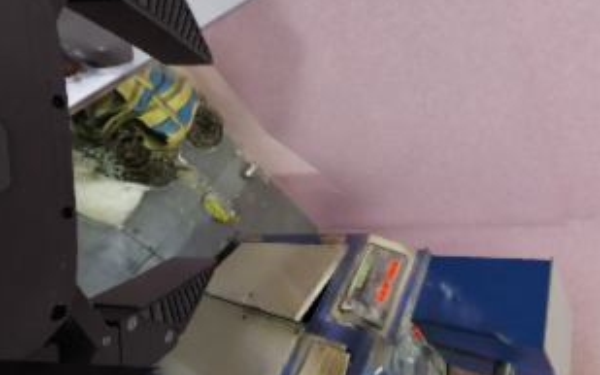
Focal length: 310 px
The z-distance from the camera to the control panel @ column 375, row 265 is 69 cm.
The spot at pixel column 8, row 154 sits 6 cm from the camera.
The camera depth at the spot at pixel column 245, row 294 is 83 cm.
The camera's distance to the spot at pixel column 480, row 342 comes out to 51 cm.
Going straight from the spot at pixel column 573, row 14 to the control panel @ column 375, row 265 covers 59 cm.
